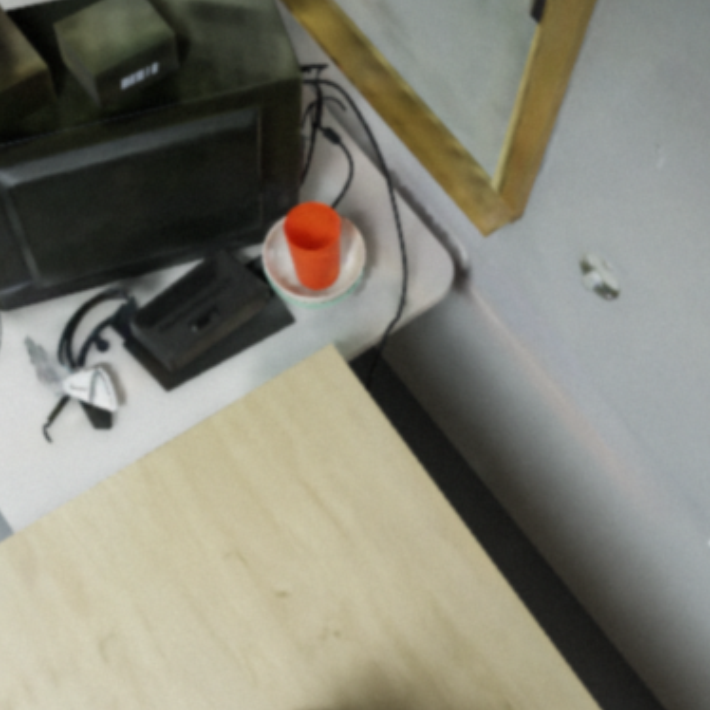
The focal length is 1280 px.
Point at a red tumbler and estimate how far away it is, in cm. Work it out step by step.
Pixel: (319, 268)
Opposite edges: (290, 252), (339, 238)
Size in pixels = √((339 − 290)² + (252 − 238)²) = 51 px
True size ≈ 7.2 cm
Distance = focal length × true size ÷ size in pixels = 1280 × 7.2 ÷ 51 = 180.7 cm
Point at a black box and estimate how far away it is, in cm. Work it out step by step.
Pixel: (204, 317)
Opposite edges: (148, 349), (250, 271)
Size in pixels = √((250 − 148)² + (349 − 271)²) = 128 px
True size ≈ 18.6 cm
Distance = focal length × true size ÷ size in pixels = 1280 × 18.6 ÷ 128 = 186.0 cm
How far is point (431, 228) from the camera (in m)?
2.10
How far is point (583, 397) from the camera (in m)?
1.98
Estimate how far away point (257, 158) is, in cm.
170.7
